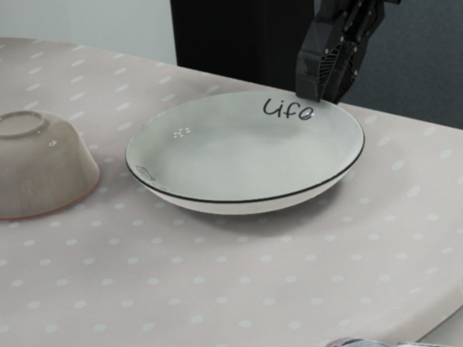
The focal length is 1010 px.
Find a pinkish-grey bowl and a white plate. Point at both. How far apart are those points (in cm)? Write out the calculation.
Pinkish-grey bowl: pixel (21, 181), depth: about 83.7 cm
White plate: pixel (222, 130), depth: about 95.3 cm
Gap in the image plane: about 16.4 cm
Depth gap = 95.3 - 83.7 = 11.6 cm
Straight-line distance = sqrt(gap in the image plane^2 + depth gap^2) = sqrt(16.4^2 + 11.6^2) = 20.1 cm
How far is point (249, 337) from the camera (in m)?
0.684
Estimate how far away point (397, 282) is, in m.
0.734
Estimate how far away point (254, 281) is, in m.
0.745
